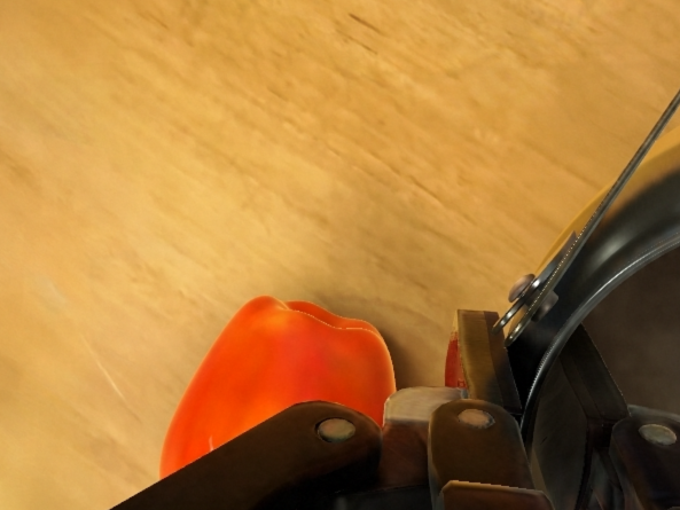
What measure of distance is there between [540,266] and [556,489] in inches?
1.41

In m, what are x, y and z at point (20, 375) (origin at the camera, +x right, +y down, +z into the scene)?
(-0.127, 0.048, 0.382)

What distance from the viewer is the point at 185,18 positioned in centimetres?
31.1

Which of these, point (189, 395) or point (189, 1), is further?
point (189, 1)

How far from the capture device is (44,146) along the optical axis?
1.138 ft

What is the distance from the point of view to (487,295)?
0.30 metres

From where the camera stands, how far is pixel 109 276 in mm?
352

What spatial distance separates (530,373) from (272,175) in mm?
175

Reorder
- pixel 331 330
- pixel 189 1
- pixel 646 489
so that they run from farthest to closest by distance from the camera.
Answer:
pixel 189 1 → pixel 331 330 → pixel 646 489

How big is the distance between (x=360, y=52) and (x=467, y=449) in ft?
0.64

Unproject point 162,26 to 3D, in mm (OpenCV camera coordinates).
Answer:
(-59, -75, 315)

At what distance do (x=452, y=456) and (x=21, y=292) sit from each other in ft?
0.95

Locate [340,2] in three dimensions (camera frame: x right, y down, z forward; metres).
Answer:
(0.000, -0.077, 0.289)

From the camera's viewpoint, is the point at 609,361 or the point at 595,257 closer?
the point at 595,257

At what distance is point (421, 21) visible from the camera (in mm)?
281

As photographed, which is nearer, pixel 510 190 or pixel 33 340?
pixel 510 190

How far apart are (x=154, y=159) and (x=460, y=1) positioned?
120mm

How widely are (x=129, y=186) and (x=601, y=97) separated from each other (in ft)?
0.54

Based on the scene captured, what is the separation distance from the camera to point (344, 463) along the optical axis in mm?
114

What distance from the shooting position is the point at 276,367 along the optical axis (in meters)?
0.27

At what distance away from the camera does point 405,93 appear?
0.29 meters

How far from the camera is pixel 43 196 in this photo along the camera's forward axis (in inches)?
13.91

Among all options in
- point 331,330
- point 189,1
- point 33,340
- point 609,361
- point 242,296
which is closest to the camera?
point 609,361
